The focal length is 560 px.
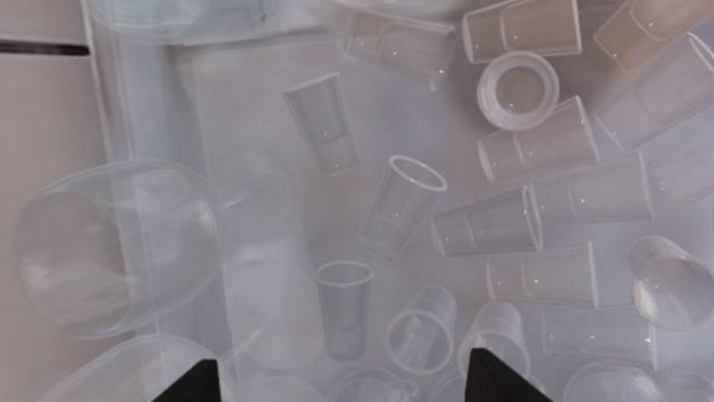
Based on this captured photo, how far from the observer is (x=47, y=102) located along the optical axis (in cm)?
29.1

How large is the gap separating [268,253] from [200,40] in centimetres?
13.6

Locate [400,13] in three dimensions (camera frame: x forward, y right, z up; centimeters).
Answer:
(30.2, 2.3, 10.1)

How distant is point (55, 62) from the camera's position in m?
0.296

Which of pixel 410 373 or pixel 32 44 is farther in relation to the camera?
pixel 410 373

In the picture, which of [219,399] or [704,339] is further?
[704,339]

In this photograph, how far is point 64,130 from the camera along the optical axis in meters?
0.301

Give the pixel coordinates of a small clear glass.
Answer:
[331,114]

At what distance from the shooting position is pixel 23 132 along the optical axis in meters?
0.277

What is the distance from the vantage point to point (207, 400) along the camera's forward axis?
0.101 m

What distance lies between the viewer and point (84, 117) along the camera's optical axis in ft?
1.030

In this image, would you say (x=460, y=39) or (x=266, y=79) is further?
(x=266, y=79)

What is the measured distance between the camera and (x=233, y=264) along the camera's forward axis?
36.2cm

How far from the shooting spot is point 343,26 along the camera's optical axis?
31.3 centimetres

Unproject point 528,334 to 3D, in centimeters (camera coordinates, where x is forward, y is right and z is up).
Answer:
(31.3, 9.5, -7.4)

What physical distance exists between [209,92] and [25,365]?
17.7cm

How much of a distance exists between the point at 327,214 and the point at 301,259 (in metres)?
0.034

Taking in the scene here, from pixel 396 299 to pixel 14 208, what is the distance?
0.206m
